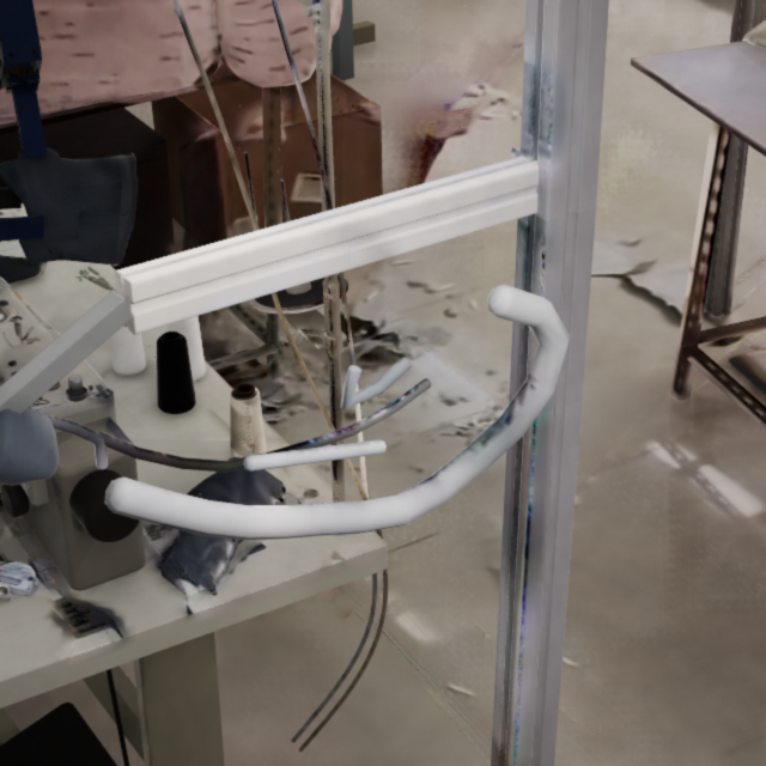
Comparing the long thin brown rod located at (184, 24) and the black thread cone located at (175, 370), the more distant object is the black thread cone.
A gripper closing on the black thread cone located at (175, 370) needs an opening of about 0.05 meters.
The real-world length of the black thread cone located at (175, 370) comes to approximately 0.12 meters.
The distance between the lens and the white thread cone located at (243, 430) is 2.43 meters.
